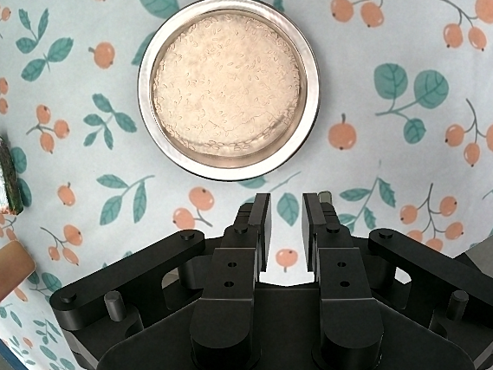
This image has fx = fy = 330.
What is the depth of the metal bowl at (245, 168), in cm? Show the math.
Physical size ≈ 13.5 cm
Edges: (163, 154), (294, 23)
Apparent size = √((294 - 163)² + (154 - 23)²) = 185 px
Depth = focal length · physical size / apparent size = 330 · 13.5 / 185 = 24.1 cm
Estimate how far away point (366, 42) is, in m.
0.254
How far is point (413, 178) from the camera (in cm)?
27.7
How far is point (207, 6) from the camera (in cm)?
21.6
